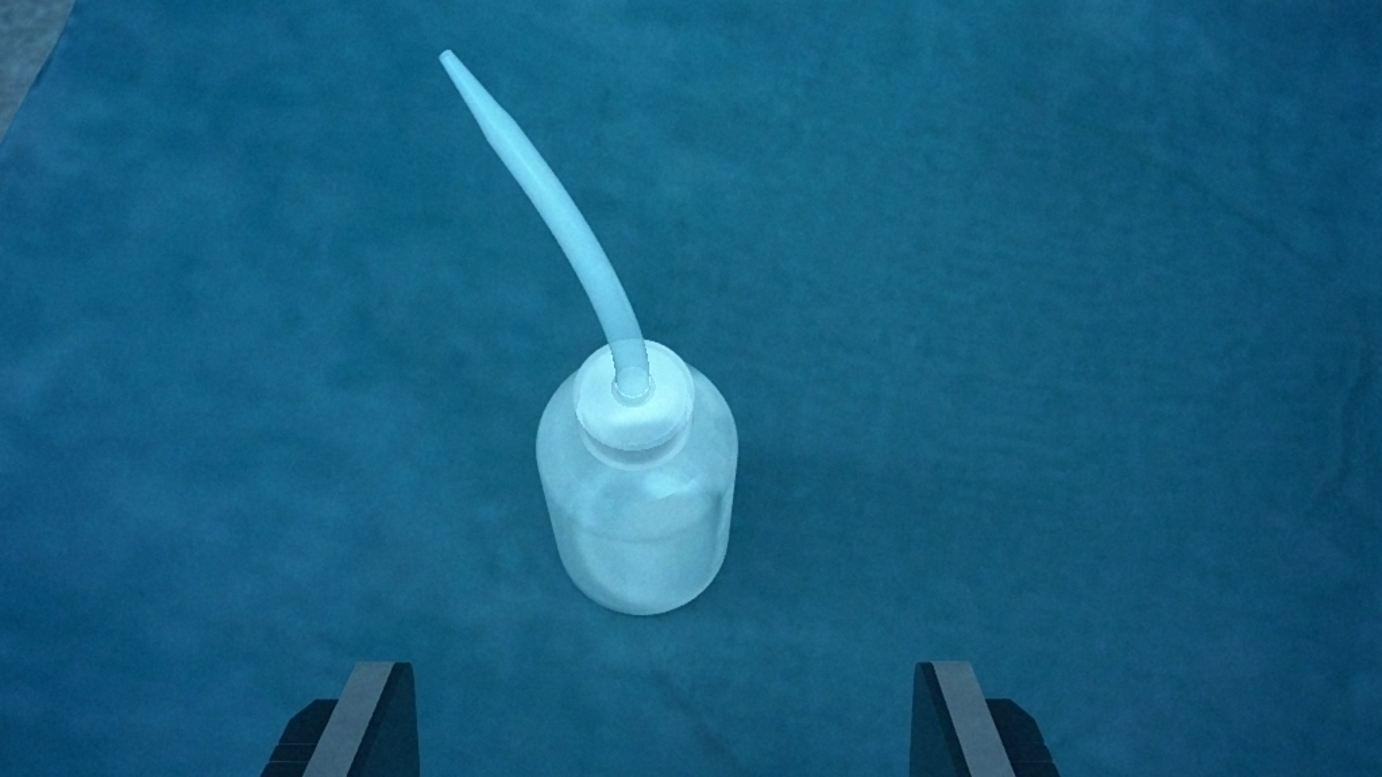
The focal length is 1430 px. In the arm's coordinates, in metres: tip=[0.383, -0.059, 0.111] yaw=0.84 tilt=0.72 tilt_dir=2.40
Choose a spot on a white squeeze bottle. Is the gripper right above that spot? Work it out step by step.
White squeeze bottle: pixel (620, 447)
Spot straight below the gripper: below the image
Error right in the image ≈ -0.011 m
Error up in the image ≈ 0.080 m
Image right, in the arm's axes = (cos(yaw), sin(yaw)) = (cos(0.84), sin(0.84)) = (0.667, 0.745)
Image up, in the arm's axes = (-sin(yaw), cos(yaw)) = (-0.745, 0.667)
Move = error right · image right + error up · image up = -0.011 · (0.667, 0.745) + 0.080 · (-0.745, 0.667) = (-0.067, 0.045) m
Goal = tip + move = (0.383, -0.059) + (-0.067, 0.045) = (0.316, -0.014) m
Distance to move = √((-0.067)² + 0.045²) = 0.081 m
Lined up (within 0.02 m)? 0.081 ≥ 0.02, so no
